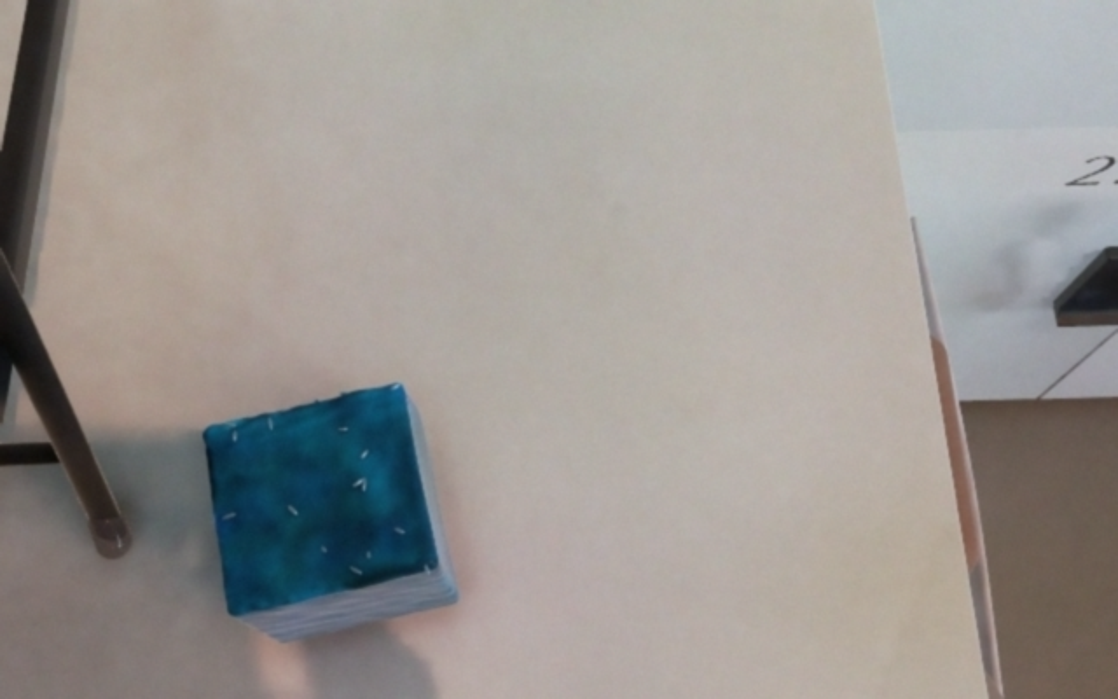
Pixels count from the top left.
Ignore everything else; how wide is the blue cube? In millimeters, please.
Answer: 65
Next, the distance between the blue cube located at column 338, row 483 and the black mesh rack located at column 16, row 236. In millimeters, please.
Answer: 115
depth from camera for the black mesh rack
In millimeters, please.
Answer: 319
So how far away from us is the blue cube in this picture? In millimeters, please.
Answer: 316
